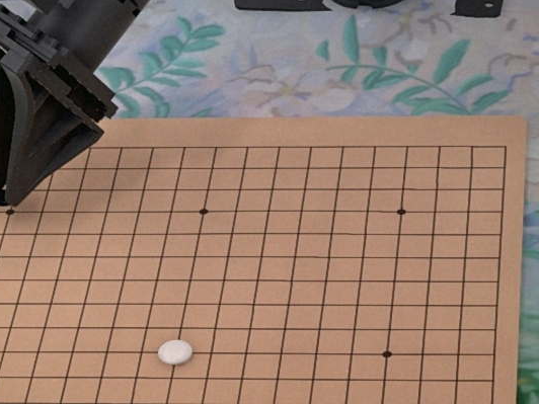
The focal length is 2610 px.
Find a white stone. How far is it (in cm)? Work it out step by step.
Pixel: (170, 349)
Edge pixels: (158, 352), (192, 352)
Apparent size = 192 - 158 = 34 px
Physical size ≈ 2.2 cm
Depth = focal length · physical size / apparent size = 2610 · 2.2 / 34 = 168.9 cm
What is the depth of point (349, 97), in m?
1.865
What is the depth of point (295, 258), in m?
1.730
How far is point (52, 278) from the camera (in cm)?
173.9
